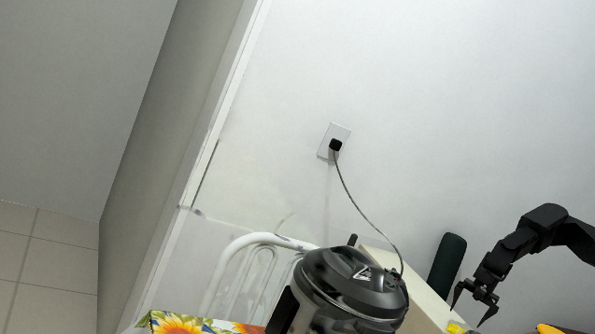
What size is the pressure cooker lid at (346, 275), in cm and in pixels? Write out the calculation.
Actual size ≈ 26.0 cm
Edge pixels: (305, 253), (405, 307)
Size in pixels = √((405 - 305)² + (307 - 253)²) = 114 px
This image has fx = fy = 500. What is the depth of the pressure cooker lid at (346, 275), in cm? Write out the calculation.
Distance from the camera = focal length × actual size / size in pixels = 500 × 26.0 / 114 = 114.0 cm
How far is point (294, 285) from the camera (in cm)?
114.8
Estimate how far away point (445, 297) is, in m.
1.95
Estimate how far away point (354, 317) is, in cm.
106.1
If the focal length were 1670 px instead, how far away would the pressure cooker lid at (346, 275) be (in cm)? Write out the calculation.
Distance from the camera = focal length × actual size / size in pixels = 1670 × 26.0 / 114 = 380.9 cm
